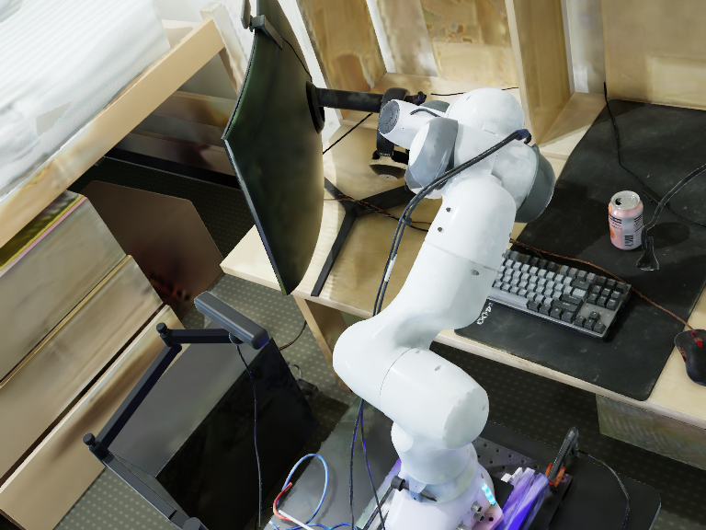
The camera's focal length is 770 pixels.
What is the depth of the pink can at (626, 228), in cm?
159.1
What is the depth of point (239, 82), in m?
2.77
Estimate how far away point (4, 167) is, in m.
2.13
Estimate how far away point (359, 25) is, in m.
2.19
